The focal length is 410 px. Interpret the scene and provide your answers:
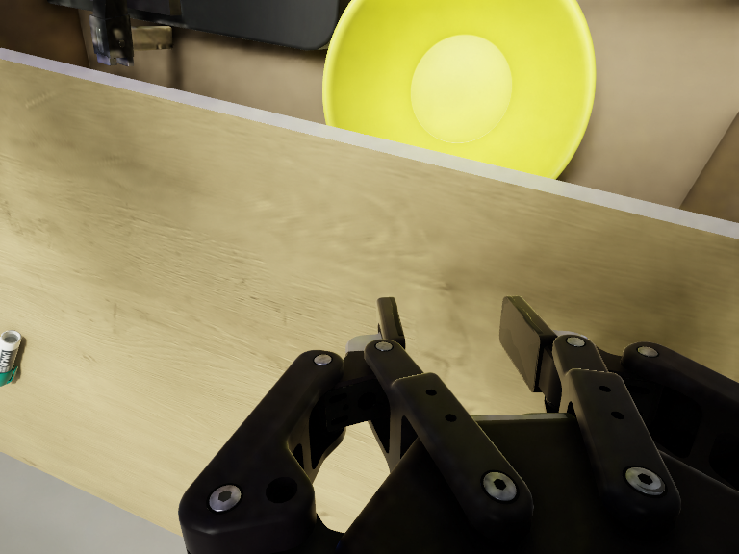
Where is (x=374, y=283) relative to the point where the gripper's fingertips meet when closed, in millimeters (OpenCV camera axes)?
(-29, -12, 101)

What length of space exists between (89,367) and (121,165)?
27.5 centimetres

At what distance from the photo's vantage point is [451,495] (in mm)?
76

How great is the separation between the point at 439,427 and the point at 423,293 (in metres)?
0.183

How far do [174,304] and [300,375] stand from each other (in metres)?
0.282

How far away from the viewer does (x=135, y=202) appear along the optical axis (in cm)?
30.3

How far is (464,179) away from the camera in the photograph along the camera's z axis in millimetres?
219

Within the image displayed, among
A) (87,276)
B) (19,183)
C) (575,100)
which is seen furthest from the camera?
(87,276)

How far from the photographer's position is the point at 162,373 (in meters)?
0.411

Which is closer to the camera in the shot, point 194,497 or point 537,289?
point 194,497

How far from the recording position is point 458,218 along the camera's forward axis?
0.231 m

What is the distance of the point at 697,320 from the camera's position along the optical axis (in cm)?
21.9

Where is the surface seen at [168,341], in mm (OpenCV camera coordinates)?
(-186, 60, 379)

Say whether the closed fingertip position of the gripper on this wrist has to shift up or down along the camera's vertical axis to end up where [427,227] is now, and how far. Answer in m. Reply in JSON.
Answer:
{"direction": "up", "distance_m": 0.045}

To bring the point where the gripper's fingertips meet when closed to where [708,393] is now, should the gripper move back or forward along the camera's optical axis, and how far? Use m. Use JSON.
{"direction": "back", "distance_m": 0.070}

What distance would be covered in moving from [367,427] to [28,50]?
0.444m

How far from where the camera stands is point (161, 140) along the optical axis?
0.268 meters

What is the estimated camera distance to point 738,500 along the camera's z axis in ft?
0.244

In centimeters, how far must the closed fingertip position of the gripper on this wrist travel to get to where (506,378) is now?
13.4

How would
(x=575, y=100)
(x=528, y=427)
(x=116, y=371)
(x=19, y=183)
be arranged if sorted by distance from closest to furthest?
(x=528, y=427) → (x=575, y=100) → (x=19, y=183) → (x=116, y=371)

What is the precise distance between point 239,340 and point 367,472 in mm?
174

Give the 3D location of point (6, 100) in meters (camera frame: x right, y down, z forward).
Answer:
(-0.259, -0.126, 0.292)

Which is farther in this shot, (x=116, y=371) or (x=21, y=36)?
(x=116, y=371)

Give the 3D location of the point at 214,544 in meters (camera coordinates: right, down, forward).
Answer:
(-0.026, 0.045, 0.069)

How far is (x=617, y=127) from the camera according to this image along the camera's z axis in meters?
0.303

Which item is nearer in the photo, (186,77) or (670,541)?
(670,541)

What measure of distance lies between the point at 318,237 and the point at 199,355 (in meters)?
0.190
